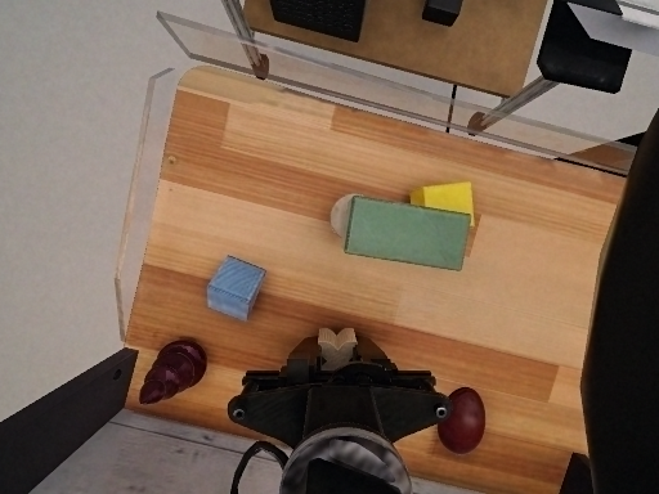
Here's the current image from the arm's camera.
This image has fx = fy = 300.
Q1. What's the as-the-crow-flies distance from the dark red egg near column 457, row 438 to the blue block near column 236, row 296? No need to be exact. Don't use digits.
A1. Eighteen centimetres.

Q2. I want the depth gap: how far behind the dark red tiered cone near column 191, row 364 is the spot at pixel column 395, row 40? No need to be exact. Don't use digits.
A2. Thirty-six centimetres.

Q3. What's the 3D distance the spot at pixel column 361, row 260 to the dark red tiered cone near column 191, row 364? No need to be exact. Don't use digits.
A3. Thirteen centimetres.

